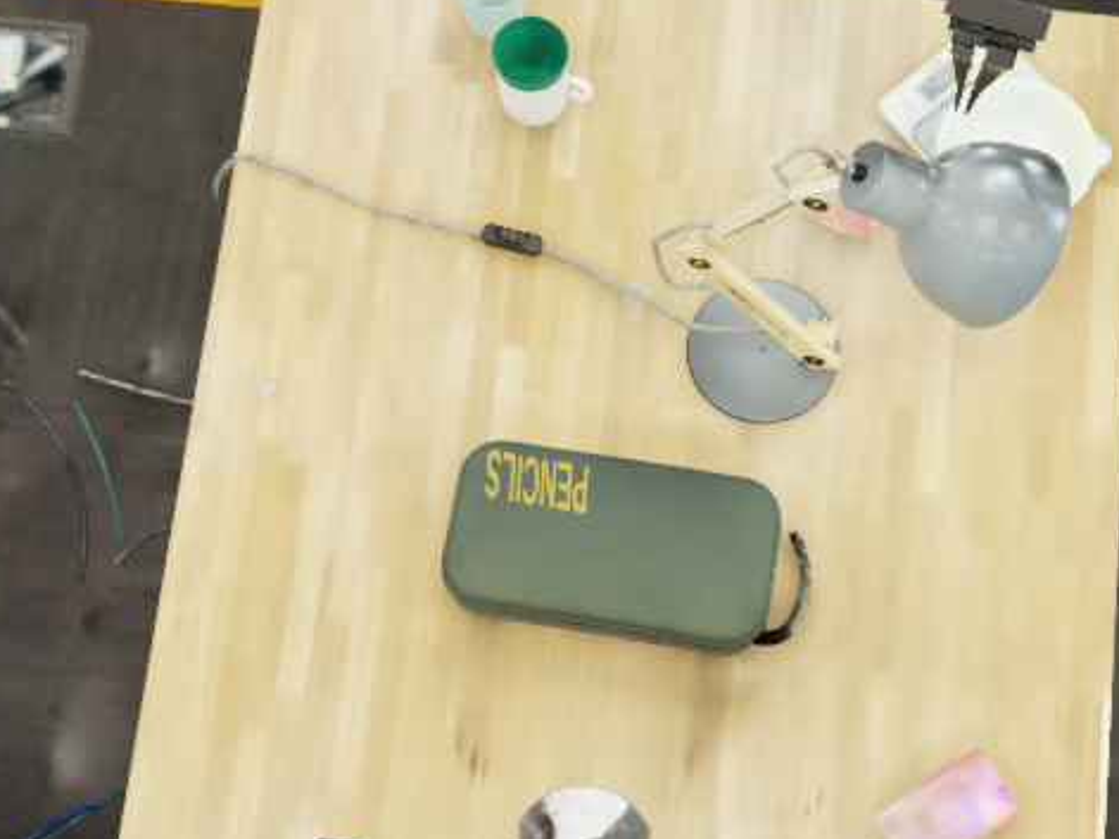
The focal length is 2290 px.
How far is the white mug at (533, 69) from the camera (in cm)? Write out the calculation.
Actual size: about 11.0 cm
Edges: (510, 21), (557, 116)
Size in the image = sqrt((557 - 510)^2 + (116 - 21)^2) = 106 px
Depth = focal length * actual size / size in the image = 2290 * 11.0 / 106 = 237.6 cm
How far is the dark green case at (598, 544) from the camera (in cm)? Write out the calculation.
Actual size: about 34.7 cm
Edges: (449, 520), (812, 579)
Size in the image = sqrt((812 - 449)^2 + (579 - 520)^2) = 368 px
Depth = focal length * actual size / size in the image = 2290 * 34.7 / 368 = 215.9 cm
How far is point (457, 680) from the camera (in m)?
2.15
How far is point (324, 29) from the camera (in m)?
2.34
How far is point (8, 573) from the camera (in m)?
2.91
